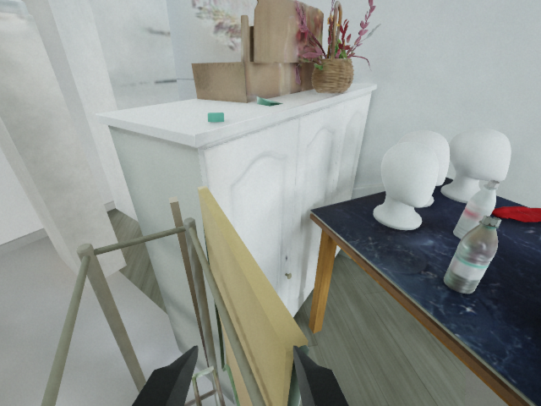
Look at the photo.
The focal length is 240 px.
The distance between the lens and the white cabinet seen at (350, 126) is 4 ft.
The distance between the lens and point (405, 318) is 5 ft.
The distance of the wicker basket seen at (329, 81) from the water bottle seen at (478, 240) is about 2 ft.
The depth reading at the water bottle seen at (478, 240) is 2 ft.
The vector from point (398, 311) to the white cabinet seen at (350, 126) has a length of 4 ft.
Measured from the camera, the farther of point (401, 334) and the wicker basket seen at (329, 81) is point (401, 334).
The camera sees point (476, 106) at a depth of 4 ft.
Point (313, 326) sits 4 ft from the camera.
